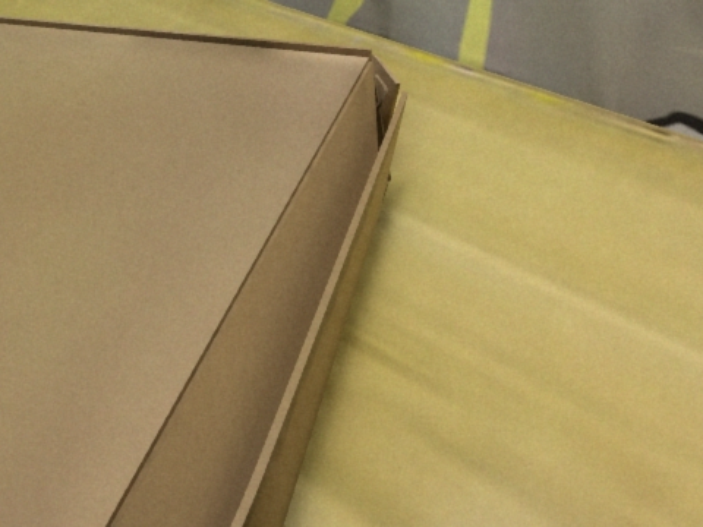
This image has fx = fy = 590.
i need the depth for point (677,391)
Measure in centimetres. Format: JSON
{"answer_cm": 15.6}

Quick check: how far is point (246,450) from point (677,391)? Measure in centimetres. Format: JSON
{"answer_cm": 11.2}

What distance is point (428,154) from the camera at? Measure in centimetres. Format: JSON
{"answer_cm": 22.3}

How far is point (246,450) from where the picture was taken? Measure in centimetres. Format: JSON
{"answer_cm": 11.5}

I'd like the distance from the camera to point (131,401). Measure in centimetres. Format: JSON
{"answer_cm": 10.3}

